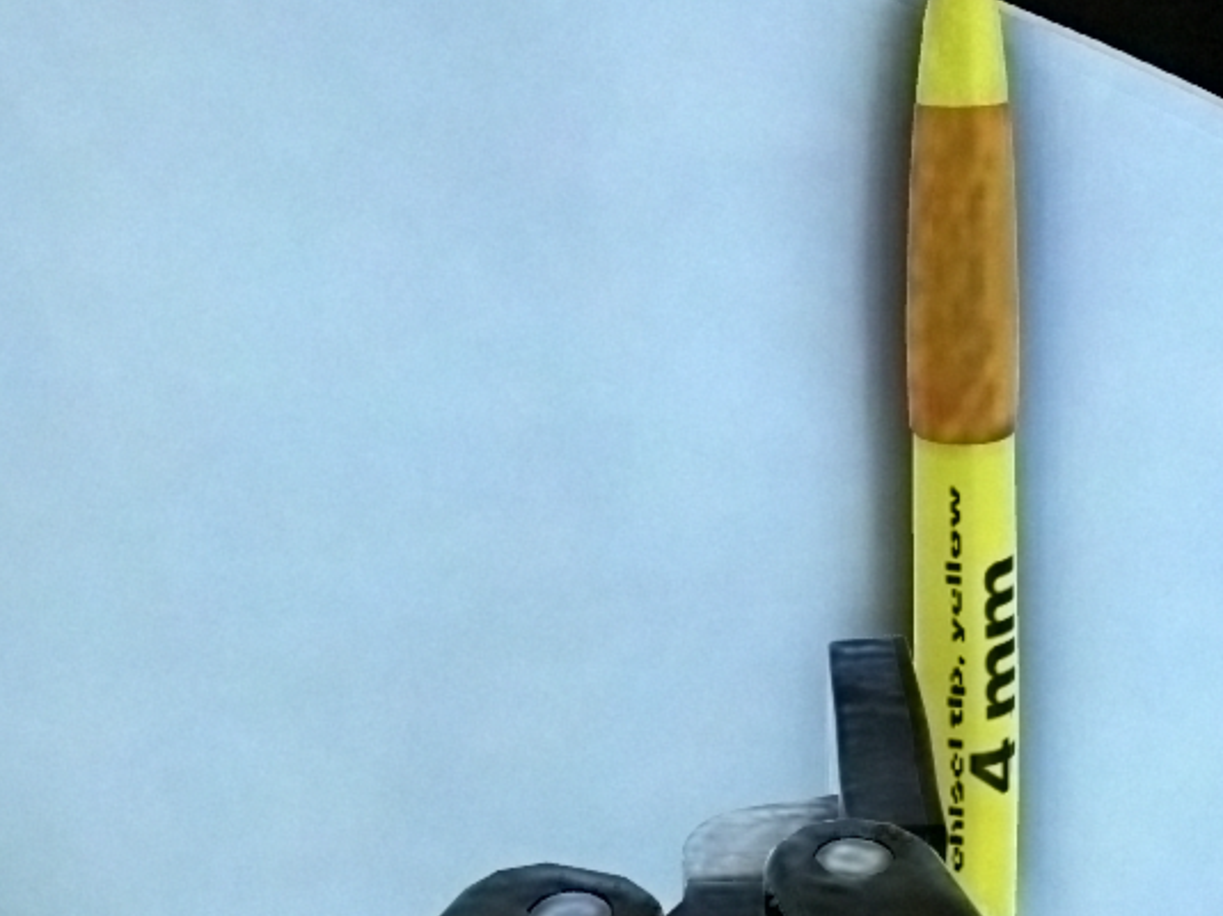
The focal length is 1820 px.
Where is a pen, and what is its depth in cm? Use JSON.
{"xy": [960, 628], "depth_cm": 19.9}
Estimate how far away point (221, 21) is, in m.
0.194
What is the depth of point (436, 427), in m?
0.205
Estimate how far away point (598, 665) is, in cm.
21.2
